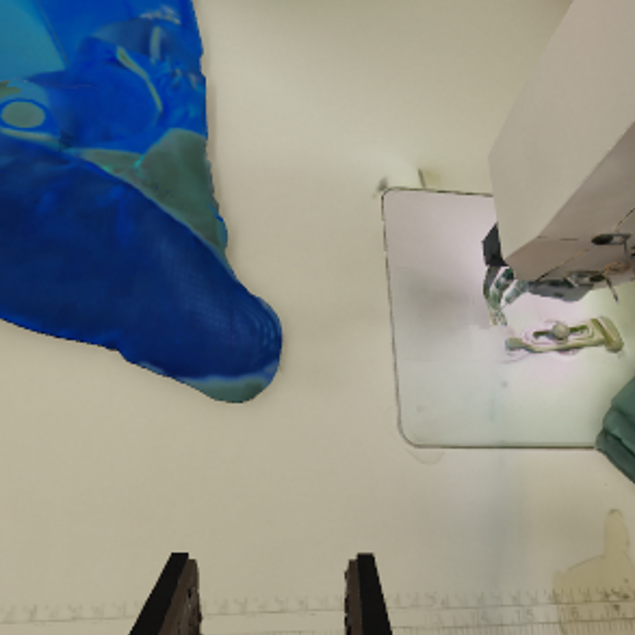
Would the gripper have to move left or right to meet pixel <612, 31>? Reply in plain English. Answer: right
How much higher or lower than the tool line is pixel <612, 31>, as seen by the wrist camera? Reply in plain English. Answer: Moving 14.9cm up aligns it.
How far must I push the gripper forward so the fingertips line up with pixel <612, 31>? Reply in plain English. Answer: Estimated 11.4cm.
